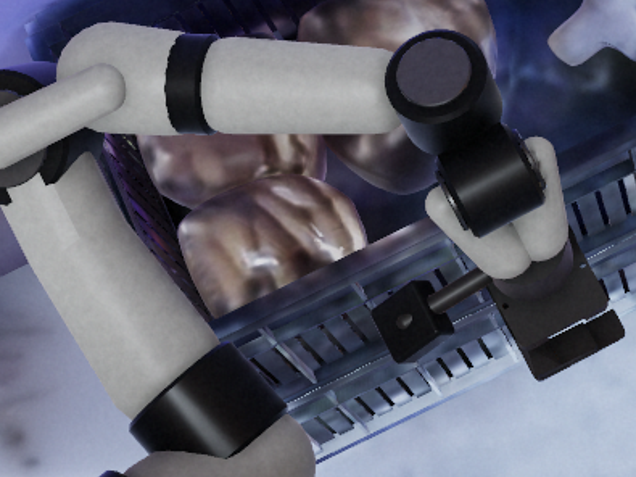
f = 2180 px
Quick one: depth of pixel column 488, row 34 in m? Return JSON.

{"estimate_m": 2.11}

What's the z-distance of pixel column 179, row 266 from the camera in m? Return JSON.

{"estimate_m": 2.20}

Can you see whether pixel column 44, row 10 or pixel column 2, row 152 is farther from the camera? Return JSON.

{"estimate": "pixel column 44, row 10"}

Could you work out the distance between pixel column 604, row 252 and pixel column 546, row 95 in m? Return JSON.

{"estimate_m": 0.17}

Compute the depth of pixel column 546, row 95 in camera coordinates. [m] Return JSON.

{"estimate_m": 2.23}

